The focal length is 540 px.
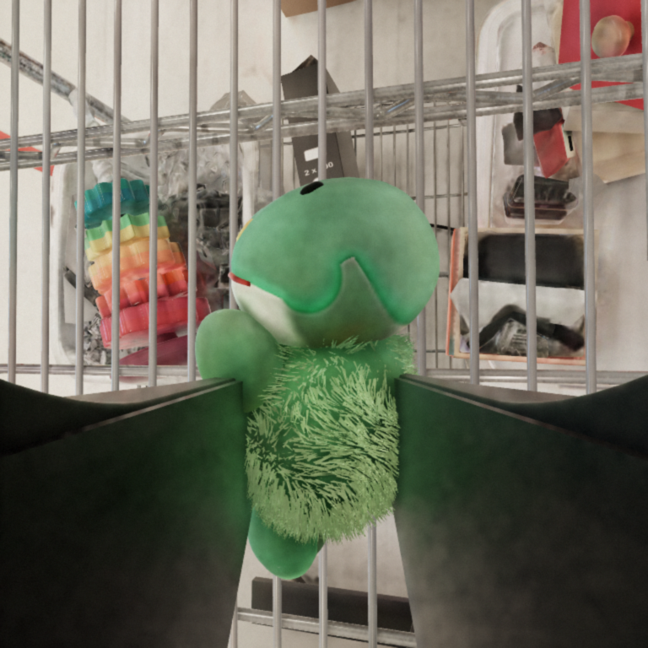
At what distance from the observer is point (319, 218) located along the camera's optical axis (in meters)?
0.076

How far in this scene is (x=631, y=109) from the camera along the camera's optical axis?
0.418m

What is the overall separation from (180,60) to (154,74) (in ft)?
3.096

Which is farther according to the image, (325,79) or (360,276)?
(325,79)

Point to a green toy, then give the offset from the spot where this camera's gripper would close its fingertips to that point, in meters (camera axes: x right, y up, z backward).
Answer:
(311, 339), offset (-0.001, 0.011, 0.026)

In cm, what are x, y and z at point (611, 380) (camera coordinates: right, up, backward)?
(10.2, -2.0, -19.1)

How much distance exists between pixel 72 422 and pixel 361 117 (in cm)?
22.8

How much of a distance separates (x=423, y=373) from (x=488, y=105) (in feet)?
0.386

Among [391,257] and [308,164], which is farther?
[308,164]

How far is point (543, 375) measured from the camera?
19.7cm

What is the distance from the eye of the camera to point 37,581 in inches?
1.10

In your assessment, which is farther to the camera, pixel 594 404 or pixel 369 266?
pixel 369 266

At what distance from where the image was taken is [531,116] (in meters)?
0.199

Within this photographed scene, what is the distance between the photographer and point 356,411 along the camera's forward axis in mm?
83

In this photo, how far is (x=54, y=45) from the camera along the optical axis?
3.798ft

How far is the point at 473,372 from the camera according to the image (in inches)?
7.94

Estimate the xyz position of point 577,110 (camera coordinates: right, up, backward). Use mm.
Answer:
(204, 172, -432)

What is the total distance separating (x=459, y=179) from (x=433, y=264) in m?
0.878
